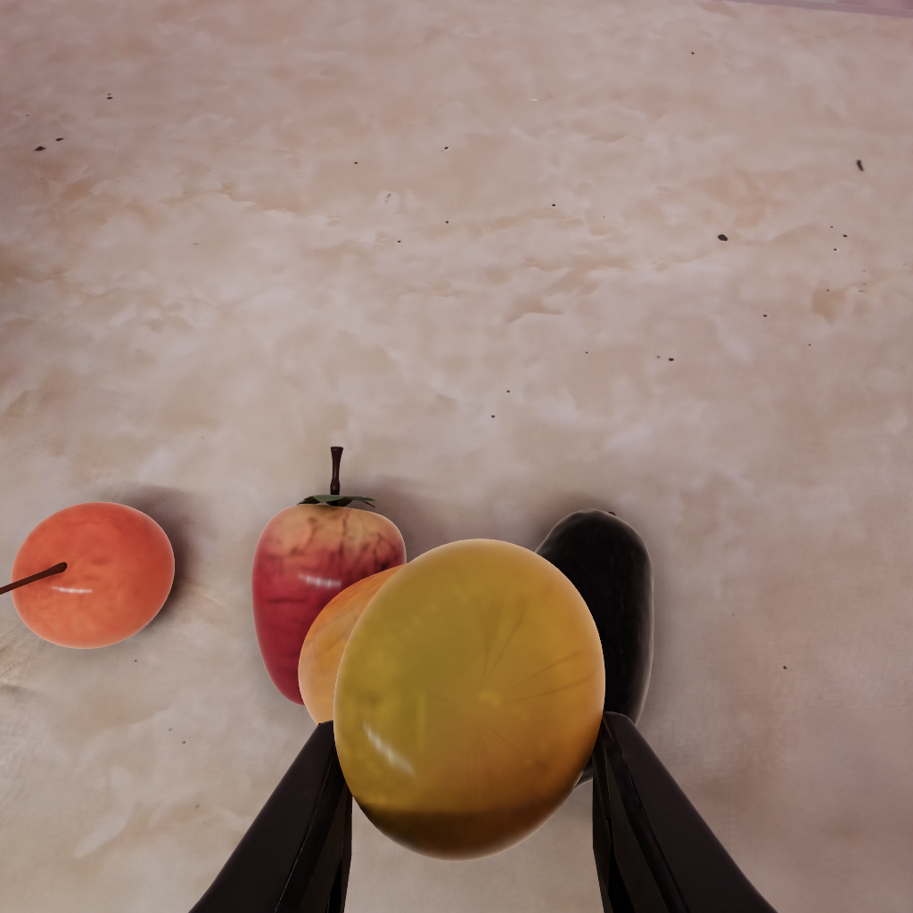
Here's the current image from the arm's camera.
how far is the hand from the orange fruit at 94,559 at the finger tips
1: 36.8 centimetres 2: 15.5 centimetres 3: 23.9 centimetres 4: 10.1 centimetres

2

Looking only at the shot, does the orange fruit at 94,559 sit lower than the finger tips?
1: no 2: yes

1

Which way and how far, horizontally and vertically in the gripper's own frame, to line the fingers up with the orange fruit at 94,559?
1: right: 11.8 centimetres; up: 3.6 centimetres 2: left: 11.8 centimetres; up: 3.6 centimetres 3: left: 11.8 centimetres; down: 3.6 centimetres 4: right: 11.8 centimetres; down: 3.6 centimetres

3

